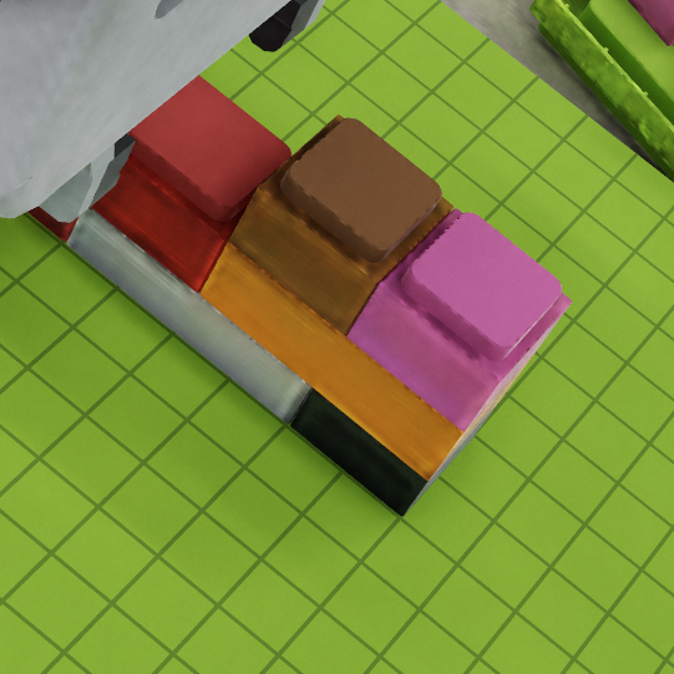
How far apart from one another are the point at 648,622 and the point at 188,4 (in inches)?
7.67

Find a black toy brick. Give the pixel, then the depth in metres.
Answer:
(323,427), 0.562 metres

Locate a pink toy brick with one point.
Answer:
[474, 320]

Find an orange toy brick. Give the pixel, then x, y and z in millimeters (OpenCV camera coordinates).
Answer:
(285, 315), at (-11, -4, 549)

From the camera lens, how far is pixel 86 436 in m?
0.546

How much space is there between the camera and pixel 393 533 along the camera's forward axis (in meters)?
0.560

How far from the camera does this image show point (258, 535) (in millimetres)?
547

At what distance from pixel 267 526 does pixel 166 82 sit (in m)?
0.117

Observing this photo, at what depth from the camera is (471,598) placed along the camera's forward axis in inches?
21.94

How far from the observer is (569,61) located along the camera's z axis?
0.685 metres

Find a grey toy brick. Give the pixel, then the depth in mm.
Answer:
[125, 269], 569 mm

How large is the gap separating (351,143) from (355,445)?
2.59 inches

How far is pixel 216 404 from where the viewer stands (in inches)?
22.18

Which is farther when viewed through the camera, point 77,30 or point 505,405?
point 505,405

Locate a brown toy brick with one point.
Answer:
(348, 237)

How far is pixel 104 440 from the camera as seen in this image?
547mm

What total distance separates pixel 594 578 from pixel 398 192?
3.94 inches

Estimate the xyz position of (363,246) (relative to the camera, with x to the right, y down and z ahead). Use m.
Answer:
(0.005, -0.018, 0.529)

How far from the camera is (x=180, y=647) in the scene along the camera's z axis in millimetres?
523

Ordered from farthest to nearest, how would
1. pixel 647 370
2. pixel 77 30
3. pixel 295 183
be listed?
pixel 647 370
pixel 295 183
pixel 77 30

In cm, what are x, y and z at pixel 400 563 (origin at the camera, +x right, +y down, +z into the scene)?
(1.4, 4.8, 55.6)

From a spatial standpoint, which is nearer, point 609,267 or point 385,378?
point 385,378
